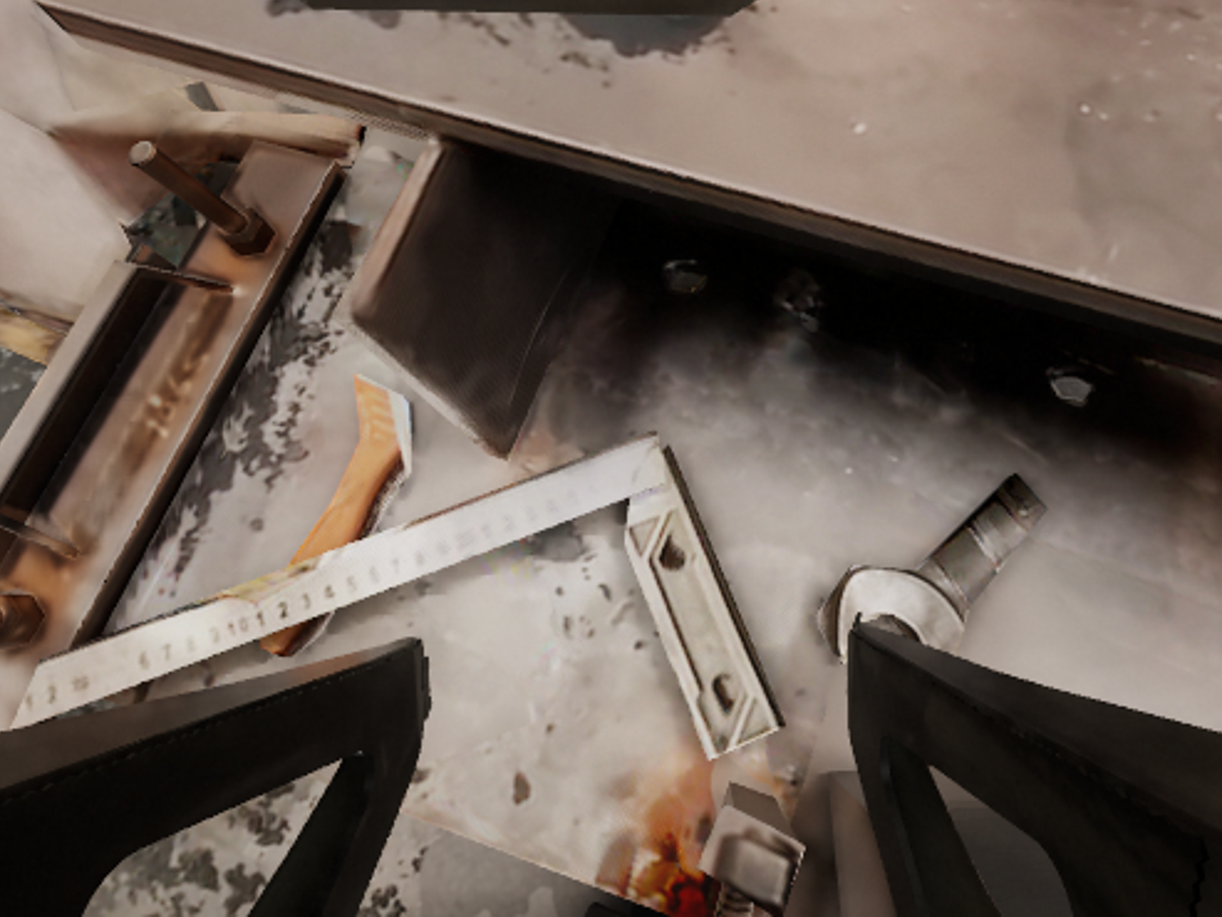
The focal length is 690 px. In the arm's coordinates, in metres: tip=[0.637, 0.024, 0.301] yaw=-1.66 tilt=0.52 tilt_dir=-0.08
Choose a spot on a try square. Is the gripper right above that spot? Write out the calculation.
Try square: at (685, 566)
Going straight down, the gripper lands at: (677, 649)
Offset right in the picture: about 0.004 m
Offset up in the picture: about 0.035 m
Picture right, in the arm's axes = (cos(yaw), sin(yaw)) = (cos(-1.66), sin(-1.66)) = (-0.089, -0.996)
Picture up, in the arm's axes = (-sin(yaw), cos(yaw)) = (0.996, -0.089)
Move = offset right * picture right + offset up * picture up = 0.004 * (-0.089, -0.996) + 0.035 * (0.996, -0.089) = (0.035, -0.007) m
New position = tip + move = (0.637, 0.024) + (0.035, -0.007) = (0.672, 0.017) m
Length of the move = sqrt(0.035^2 + (-0.007)^2) = 0.036 m
Lined up (within 0.02 m)? 0.036 >= 0.02, so no
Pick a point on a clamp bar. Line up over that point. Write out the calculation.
Clamp bar: at (214, 281)
Going straight down, the gripper lands at: (677, 649)
Offset right in the picture: about -0.239 m
Offset up in the picture: about 0.181 m
Picture right, in the arm's axes = (cos(yaw), sin(yaw)) = (cos(-1.66), sin(-1.66)) = (-0.089, -0.996)
Picture up, in the arm's axes = (-sin(yaw), cos(yaw)) = (0.996, -0.089)
Move = offset right * picture right + offset up * picture up = -0.239 * (-0.089, -0.996) + 0.181 * (0.996, -0.089) = (0.202, 0.222) m
New position = tip + move = (0.637, 0.024) + (0.202, 0.222) = (0.839, 0.246) m
Length of the move = sqrt(0.202^2 + 0.222^2) = 0.300 m
Lined up already (within 0.02 m)? 0.300 >= 0.02, so no
